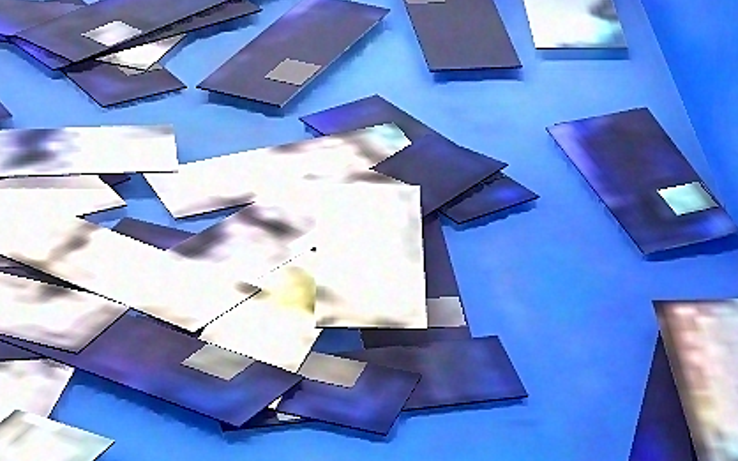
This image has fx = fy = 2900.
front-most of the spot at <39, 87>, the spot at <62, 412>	The spot at <62, 412>
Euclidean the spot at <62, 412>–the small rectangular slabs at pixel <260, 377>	0.021m
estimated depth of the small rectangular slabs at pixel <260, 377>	0.310m
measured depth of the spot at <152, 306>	0.323m
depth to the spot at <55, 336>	0.317m
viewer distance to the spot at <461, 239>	0.343m
